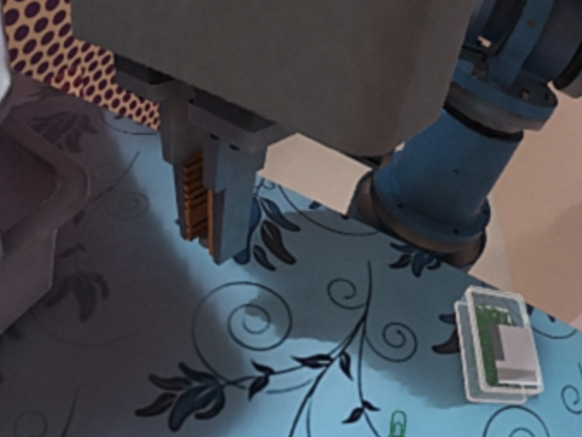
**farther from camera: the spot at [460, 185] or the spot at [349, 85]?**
spot at [460, 185]

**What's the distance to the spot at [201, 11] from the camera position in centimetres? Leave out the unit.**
8.6

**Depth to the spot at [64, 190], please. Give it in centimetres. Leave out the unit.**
15.4

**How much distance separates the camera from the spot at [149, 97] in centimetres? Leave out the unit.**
12.2

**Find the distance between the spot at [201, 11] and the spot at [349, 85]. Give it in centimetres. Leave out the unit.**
4.2

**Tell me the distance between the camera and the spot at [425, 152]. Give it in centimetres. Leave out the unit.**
35.2

